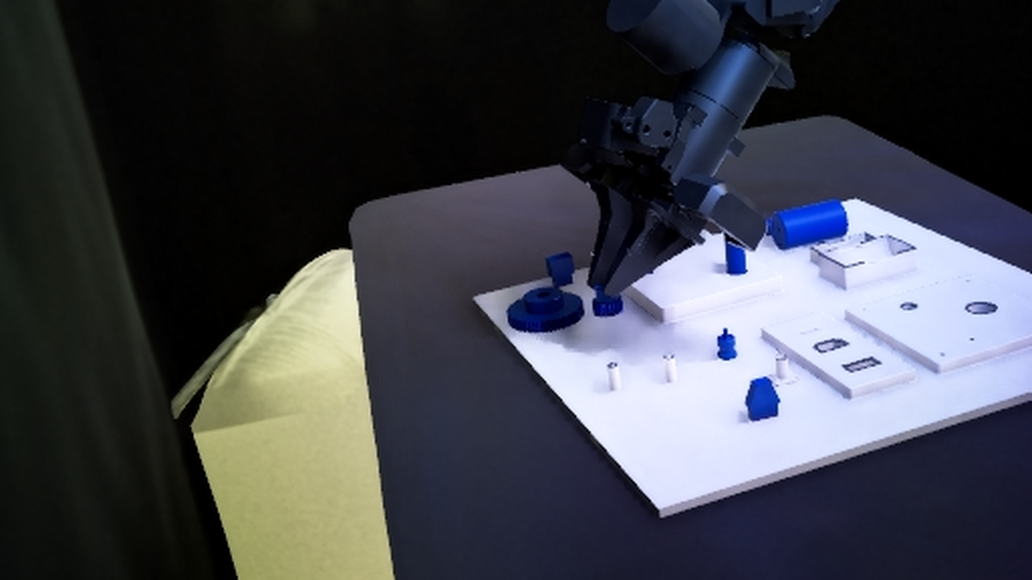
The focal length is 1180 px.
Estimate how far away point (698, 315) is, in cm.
92.2
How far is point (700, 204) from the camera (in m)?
0.775
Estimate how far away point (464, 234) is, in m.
1.202
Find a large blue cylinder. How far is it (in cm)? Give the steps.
Position in the image: (817, 216)
Edge pixels: (772, 233), (846, 216)
Size in pixels = sqrt((846 - 772)**2 + (233 - 216)**2) = 76 px
Real size ~ 6.4 cm
Distance = focal length * real size / size in pixels = 1180 * 6.4 / 76 = 99.4 cm
